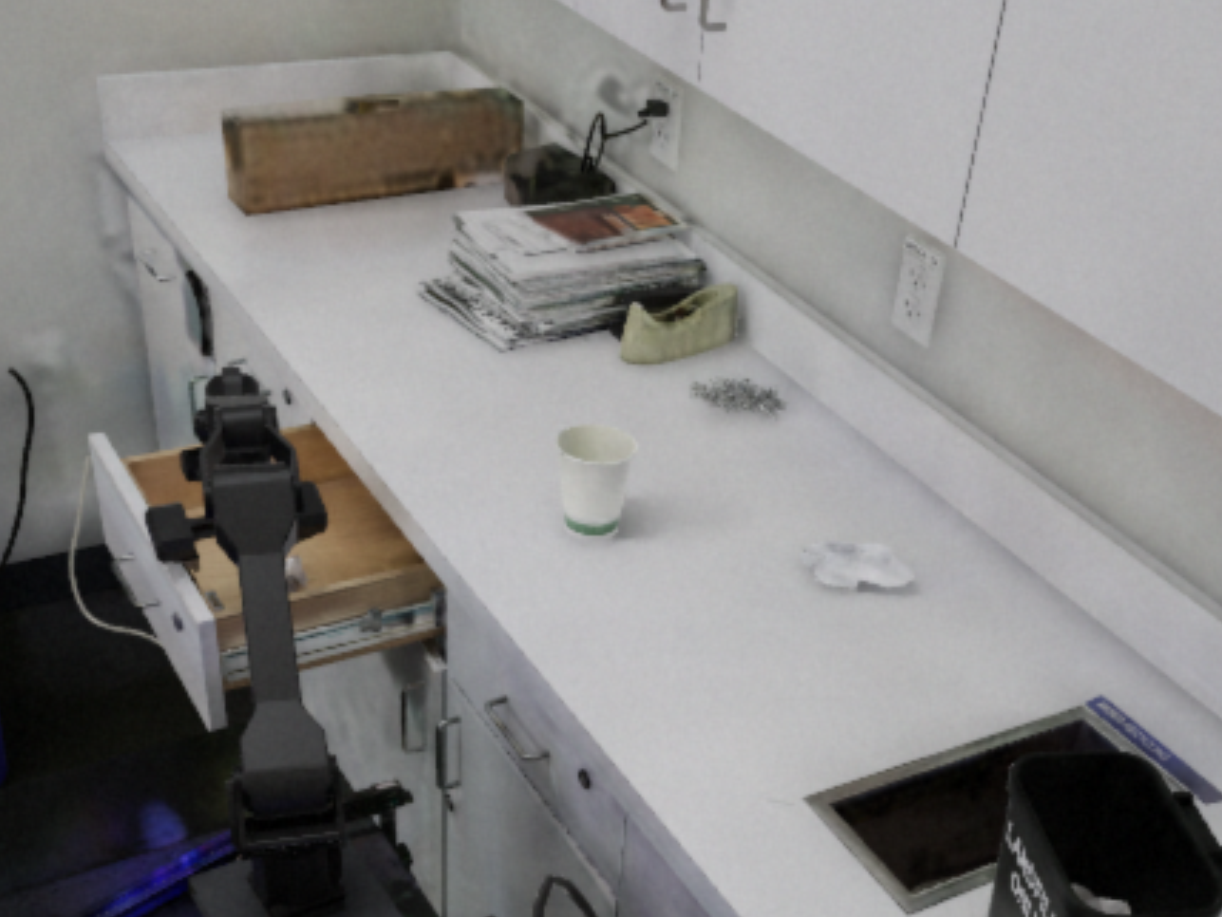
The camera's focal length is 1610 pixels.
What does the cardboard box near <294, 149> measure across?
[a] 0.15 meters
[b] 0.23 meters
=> [a] 0.15 meters
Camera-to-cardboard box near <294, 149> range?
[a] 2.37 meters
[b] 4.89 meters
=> [a] 2.37 meters
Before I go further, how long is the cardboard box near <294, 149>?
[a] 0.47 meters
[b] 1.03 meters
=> [a] 0.47 meters
